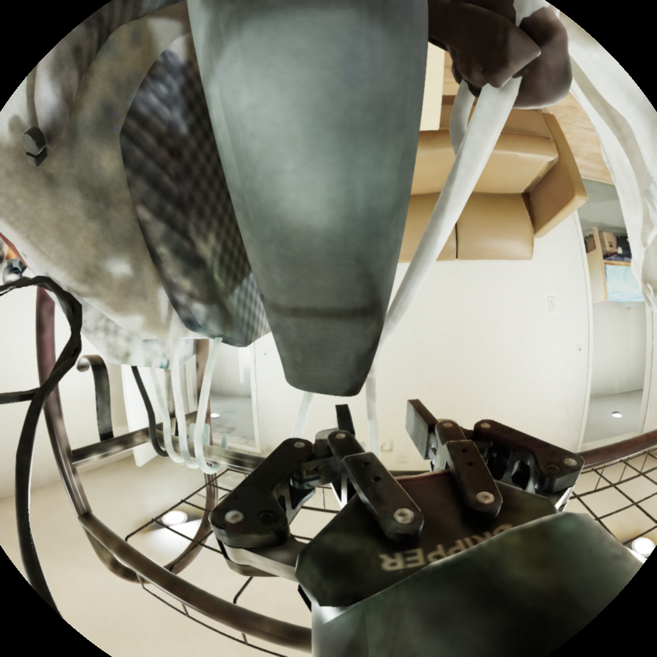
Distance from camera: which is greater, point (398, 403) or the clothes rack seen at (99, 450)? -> Point (398, 403)
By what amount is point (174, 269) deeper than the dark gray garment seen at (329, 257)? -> 101 millimeters
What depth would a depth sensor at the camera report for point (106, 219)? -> 91 millimeters
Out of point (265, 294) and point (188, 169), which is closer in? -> Point (265, 294)
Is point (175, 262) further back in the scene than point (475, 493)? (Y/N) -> Y
